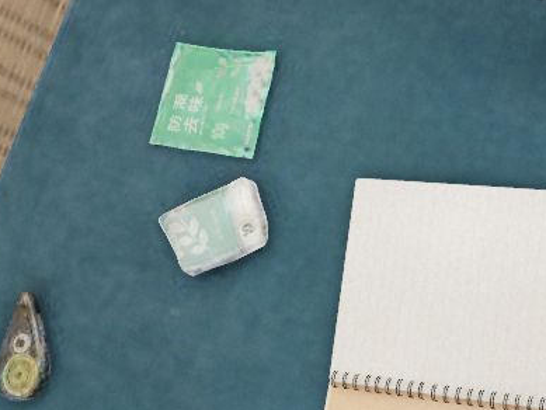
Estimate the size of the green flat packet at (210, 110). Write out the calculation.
Real span ~ 8.7 cm
Edge pixels: (204, 151), (220, 49)
Apparent span = sqrt((220 - 204)**2 + (151 - 49)**2) = 103 px
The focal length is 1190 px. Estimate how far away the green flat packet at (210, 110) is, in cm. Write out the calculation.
Depth = focal length * real span / apparent span = 1190 * 8.7 / 103 = 100.5 cm
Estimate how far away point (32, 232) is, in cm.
101.5
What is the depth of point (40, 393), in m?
0.970
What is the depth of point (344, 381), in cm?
85.0
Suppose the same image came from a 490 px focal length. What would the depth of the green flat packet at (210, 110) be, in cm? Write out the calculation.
Depth = focal length * real span / apparent span = 490 * 8.7 / 103 = 41.4 cm
